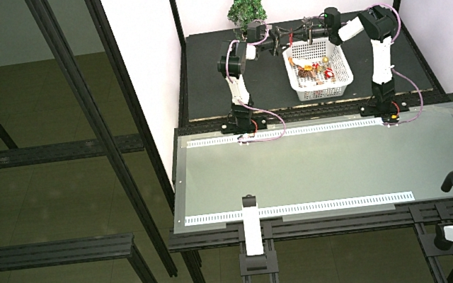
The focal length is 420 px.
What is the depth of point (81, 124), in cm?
318.6
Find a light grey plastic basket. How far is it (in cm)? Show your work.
Pixel: (287, 52)
Edge pixels: (288, 76), (346, 60)
Apparent size = √((346 − 288)² + (76 − 60)²) = 60 px
Actual size ≈ 27.6 cm
Distance = focal length × actual size ÷ apparent size = 420 × 27.6 ÷ 60 = 193.2 cm
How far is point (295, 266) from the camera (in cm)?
221.7
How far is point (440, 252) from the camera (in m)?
1.375
